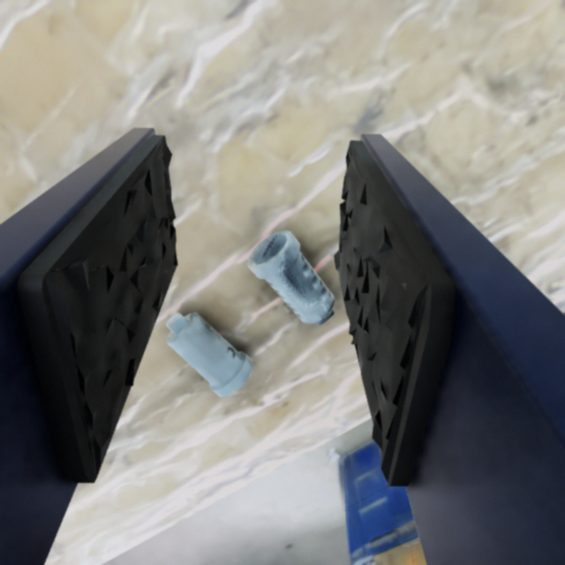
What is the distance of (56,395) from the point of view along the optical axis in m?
0.04

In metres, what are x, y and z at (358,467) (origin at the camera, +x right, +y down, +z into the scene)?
(0.241, 0.583, 1.512)

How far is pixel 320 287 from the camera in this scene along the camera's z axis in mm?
158

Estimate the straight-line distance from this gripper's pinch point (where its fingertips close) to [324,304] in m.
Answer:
0.08

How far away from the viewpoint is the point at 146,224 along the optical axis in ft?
0.22

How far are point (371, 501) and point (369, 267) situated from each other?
1483 millimetres

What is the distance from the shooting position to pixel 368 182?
2.54 inches

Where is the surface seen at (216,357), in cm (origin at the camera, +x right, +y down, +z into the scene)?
(-2.3, 2.6, 16.8)

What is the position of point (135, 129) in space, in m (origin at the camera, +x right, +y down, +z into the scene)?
(-0.025, -0.026, 0.081)

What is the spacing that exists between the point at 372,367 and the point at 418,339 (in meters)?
0.02

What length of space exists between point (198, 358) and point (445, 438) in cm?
13.4

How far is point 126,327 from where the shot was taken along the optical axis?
0.06 metres

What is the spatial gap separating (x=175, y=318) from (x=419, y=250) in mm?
133

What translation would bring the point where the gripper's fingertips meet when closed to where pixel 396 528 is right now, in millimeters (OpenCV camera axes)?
(305, 661, 1174)

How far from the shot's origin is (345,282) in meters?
0.08

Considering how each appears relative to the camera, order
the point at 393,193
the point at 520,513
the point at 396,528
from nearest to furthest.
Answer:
the point at 520,513, the point at 393,193, the point at 396,528

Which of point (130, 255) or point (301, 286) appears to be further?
point (301, 286)

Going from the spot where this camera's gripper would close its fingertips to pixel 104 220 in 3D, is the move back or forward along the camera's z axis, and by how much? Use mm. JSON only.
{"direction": "back", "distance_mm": 37}

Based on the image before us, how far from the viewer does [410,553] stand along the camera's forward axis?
117.3cm

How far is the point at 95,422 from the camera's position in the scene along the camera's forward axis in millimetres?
51

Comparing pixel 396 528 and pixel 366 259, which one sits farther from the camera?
pixel 396 528

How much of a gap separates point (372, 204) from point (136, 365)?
0.04m

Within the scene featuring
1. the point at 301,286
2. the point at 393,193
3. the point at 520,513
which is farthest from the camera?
the point at 301,286

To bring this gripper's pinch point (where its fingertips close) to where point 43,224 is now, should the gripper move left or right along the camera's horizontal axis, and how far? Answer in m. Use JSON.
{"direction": "left", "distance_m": 0.018}

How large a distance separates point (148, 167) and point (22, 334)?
1.43 inches

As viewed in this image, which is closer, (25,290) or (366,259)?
(25,290)

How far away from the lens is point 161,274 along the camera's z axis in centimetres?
7.9
